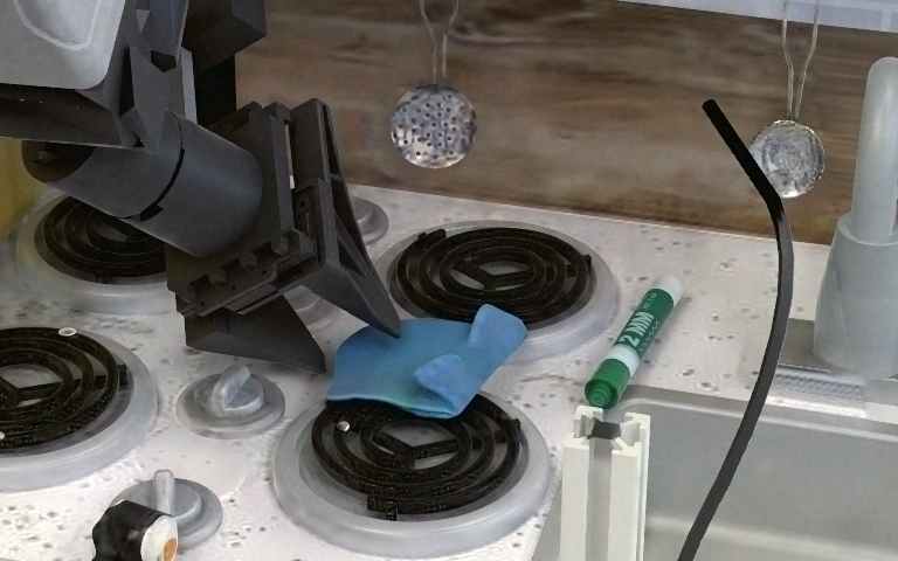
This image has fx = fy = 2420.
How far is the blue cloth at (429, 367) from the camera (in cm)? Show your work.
Physical size ≈ 9.5 cm
Opposite edges: (331, 386), (511, 353)
Size in the image = √((511 − 331)² + (386 − 353)²) = 183 px
Distance = focal length × physical size ÷ size in the image = 2420 × 9.5 ÷ 183 = 125.6 cm
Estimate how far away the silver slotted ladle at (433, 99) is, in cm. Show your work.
Physical size ≈ 7.9 cm
Opposite edges: (433, 29), (433, 168)
Size in the image = 168 − 29 = 139 px
Distance = focal length × physical size ÷ size in the image = 2420 × 7.9 ÷ 139 = 137.5 cm
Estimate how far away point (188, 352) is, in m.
1.261
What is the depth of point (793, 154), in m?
1.288
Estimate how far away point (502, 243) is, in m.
1.323
